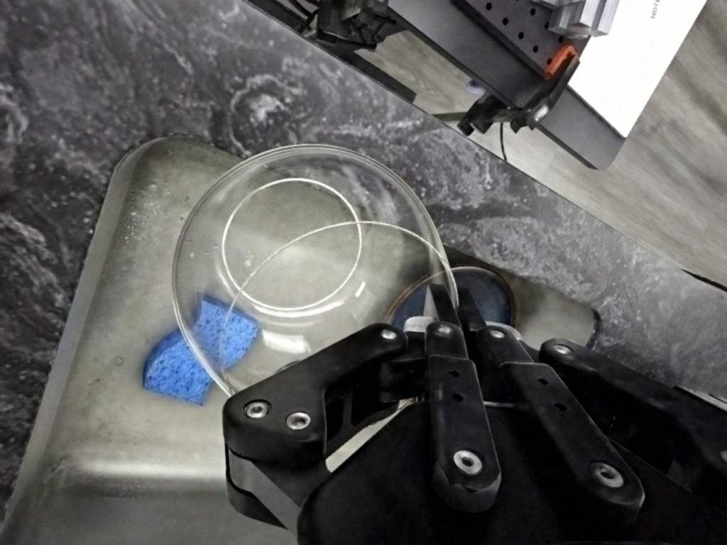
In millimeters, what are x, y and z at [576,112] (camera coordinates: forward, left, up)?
(512, -271, 204)

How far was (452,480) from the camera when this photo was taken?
6.9 cm

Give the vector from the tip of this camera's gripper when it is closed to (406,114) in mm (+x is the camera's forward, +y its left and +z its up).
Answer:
(126, 3, 132)

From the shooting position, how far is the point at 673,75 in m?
1.567

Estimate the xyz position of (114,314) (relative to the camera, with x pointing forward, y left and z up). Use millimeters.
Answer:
(402, 249, -42)

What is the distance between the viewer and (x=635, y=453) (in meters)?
0.110

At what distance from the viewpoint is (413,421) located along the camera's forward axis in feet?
0.301

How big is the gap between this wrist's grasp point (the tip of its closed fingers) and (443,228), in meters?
0.185

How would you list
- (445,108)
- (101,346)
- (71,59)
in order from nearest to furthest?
(71,59)
(101,346)
(445,108)

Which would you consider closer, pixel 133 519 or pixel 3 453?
pixel 3 453

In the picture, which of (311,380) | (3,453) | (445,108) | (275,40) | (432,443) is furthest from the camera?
(445,108)

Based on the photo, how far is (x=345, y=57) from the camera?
3.278 feet

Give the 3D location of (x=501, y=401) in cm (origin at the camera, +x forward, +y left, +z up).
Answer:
(10.6, -3.6, -3.4)

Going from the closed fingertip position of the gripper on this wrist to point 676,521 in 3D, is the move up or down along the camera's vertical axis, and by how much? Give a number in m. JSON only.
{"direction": "down", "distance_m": 0.030}

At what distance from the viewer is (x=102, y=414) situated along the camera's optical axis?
17.18 inches

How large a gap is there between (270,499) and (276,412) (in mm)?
17

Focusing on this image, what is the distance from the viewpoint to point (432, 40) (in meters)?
0.411

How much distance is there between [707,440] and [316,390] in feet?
0.286

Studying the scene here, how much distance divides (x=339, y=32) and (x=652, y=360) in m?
0.581

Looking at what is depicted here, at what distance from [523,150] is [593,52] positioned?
3.261 ft

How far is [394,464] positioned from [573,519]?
0.108ft

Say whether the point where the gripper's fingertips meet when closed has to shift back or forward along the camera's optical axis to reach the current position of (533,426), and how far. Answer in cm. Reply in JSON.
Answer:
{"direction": "back", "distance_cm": 8.5}

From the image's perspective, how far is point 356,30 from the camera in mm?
508

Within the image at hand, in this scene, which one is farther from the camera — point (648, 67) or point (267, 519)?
point (648, 67)

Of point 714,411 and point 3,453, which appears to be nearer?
point 714,411

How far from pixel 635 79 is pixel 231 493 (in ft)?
2.132

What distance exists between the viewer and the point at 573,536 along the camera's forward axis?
0.068 m
